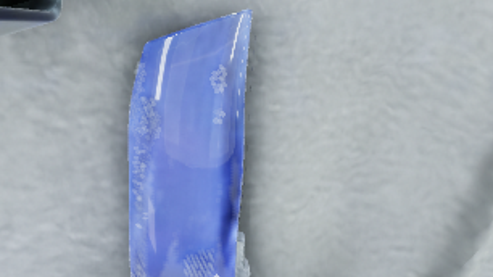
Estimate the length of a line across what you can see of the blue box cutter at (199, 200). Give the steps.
Physical size ≈ 3.2 cm
Edges: (128, 199), (239, 201)
Size in the image = √((239 − 128)² + (201 − 199)²) = 111 px
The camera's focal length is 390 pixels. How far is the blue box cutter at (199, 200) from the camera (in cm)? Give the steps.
Depth = focal length × physical size / size in the image = 390 × 3.2 / 111 = 11.2 cm
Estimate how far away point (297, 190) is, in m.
0.12
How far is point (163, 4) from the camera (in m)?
0.11
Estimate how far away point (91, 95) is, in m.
0.11
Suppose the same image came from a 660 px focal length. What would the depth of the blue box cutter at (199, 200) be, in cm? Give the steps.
Depth = focal length × physical size / size in the image = 660 × 3.2 / 111 = 19.0 cm
